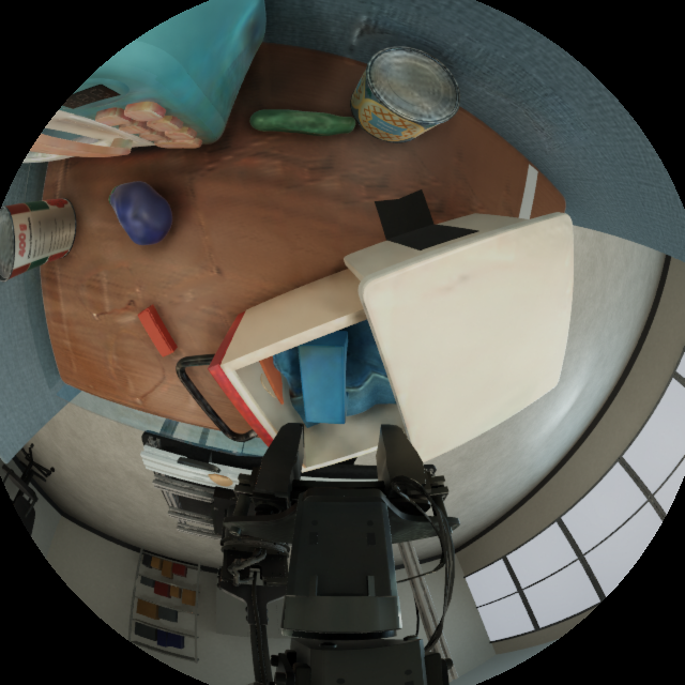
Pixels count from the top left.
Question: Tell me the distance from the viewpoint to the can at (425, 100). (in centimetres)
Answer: 10.1 centimeters.

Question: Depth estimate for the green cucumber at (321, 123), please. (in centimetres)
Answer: 13.0 centimeters.

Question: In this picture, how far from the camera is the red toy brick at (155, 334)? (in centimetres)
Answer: 18.5 centimeters.

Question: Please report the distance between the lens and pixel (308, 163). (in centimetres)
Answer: 15.6 centimeters.

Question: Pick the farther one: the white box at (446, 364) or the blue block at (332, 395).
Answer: The blue block.

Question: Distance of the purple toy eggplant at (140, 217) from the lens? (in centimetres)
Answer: 11.8 centimeters.

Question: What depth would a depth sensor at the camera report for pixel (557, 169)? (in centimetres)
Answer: 15.1 centimeters.

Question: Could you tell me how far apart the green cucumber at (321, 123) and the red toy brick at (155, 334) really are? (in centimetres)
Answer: 21.9 centimeters.

